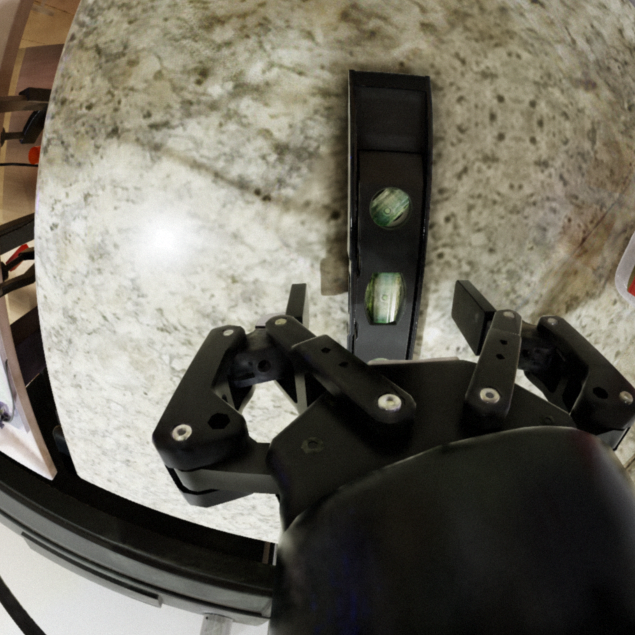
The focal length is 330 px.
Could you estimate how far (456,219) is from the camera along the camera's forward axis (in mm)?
162

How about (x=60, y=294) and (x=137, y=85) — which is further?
(x=60, y=294)

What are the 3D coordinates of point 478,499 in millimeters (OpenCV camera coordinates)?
(19, 21, 31)

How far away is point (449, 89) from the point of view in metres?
0.13

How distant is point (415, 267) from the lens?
0.16 metres

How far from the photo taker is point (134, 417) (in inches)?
9.43

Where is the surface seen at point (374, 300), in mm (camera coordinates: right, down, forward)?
(30, -9, 172)

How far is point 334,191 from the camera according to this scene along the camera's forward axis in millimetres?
159

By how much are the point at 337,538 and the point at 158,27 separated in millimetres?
217

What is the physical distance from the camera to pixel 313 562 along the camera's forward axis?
36 millimetres

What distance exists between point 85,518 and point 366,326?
1170mm

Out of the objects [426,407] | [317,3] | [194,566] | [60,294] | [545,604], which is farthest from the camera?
[194,566]

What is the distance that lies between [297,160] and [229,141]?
0.119ft

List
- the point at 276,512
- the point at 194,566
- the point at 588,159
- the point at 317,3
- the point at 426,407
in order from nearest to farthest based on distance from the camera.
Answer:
1. the point at 426,407
2. the point at 317,3
3. the point at 588,159
4. the point at 276,512
5. the point at 194,566

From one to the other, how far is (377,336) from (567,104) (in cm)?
18.1

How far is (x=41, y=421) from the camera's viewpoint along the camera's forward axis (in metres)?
1.27

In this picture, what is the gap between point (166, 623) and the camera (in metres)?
0.81

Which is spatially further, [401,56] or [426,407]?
[401,56]

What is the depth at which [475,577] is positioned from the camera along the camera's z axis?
0.02 metres

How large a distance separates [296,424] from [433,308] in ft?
0.44

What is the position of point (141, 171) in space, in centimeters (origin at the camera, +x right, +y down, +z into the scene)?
(-9.6, -8.0, 15.3)

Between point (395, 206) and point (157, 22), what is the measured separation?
0.17m

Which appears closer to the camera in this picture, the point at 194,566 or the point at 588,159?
the point at 588,159
